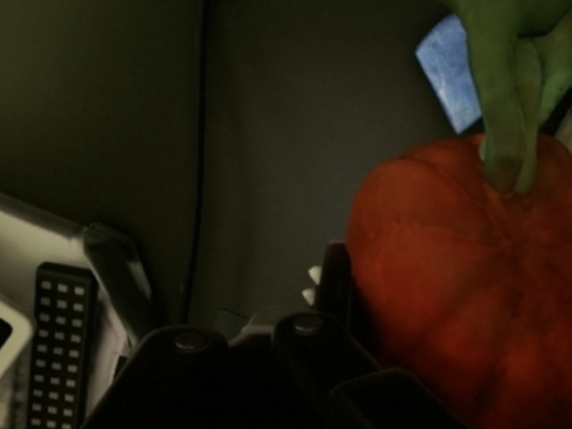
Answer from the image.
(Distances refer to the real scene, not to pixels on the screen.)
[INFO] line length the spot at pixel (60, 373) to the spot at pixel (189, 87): 0.240 m
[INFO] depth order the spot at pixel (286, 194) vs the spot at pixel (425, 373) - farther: the spot at pixel (286, 194)
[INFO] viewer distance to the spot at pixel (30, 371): 0.560 m
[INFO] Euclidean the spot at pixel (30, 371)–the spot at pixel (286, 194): 0.240 m
